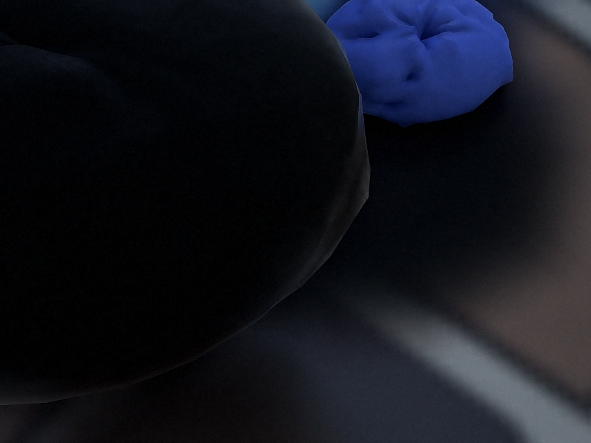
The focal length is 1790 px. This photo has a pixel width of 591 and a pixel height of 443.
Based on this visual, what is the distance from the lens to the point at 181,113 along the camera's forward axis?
563mm

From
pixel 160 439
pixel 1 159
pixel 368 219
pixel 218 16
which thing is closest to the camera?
pixel 1 159

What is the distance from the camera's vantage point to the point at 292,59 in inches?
23.37

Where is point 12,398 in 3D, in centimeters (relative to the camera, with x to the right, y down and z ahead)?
(-9.5, 5.9, 59.5)

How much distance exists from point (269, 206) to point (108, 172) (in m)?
0.06

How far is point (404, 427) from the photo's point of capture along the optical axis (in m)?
0.66

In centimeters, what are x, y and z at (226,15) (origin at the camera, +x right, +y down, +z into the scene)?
(-2.3, -6.7, 58.3)

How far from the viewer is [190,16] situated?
0.57 meters

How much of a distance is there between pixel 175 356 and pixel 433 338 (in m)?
0.12

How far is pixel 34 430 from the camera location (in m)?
0.63

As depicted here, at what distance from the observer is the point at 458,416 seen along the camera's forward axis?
0.66 metres

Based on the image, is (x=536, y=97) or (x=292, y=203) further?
(x=536, y=97)

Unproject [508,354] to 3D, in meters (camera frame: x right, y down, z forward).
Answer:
(0.081, 0.050, 0.676)

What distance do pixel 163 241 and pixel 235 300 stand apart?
42 mm

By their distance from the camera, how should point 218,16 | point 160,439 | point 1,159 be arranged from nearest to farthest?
1. point 1,159
2. point 218,16
3. point 160,439

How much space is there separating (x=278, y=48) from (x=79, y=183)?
0.285 feet

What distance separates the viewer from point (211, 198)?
56.8 centimetres

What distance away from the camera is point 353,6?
0.70 meters

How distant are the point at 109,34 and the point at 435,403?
0.20m

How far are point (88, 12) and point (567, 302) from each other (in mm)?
234

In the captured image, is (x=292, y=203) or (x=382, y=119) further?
(x=382, y=119)

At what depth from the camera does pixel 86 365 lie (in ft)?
1.89
